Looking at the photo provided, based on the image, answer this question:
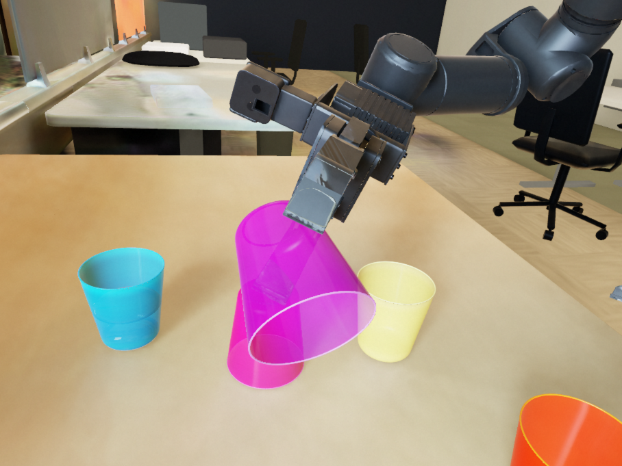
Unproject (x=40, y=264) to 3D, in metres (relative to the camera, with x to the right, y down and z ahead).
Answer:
(-0.353, 0.041, 0.565)

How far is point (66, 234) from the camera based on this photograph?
642 millimetres

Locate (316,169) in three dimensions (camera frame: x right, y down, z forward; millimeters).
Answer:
(3, -38, 261)

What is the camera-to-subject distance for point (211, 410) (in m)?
0.382

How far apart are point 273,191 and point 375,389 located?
51.3 centimetres

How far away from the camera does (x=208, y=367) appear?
1.402ft

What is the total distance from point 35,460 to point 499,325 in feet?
1.575

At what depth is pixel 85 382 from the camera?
15.67 inches

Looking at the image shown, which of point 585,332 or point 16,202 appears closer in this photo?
point 585,332

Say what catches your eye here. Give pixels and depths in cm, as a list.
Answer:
- purple plastic cup [327, 300]: 29.6 cm
- blue plastic cup [137, 297]: 40.2 cm

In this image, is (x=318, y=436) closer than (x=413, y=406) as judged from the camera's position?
Yes

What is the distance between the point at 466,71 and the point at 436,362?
0.349 meters

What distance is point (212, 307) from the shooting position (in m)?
0.512

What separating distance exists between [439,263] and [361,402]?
30.8cm

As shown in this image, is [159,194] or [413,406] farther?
[159,194]

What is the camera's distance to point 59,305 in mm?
494

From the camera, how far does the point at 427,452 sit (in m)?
0.362

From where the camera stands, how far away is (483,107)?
0.584m
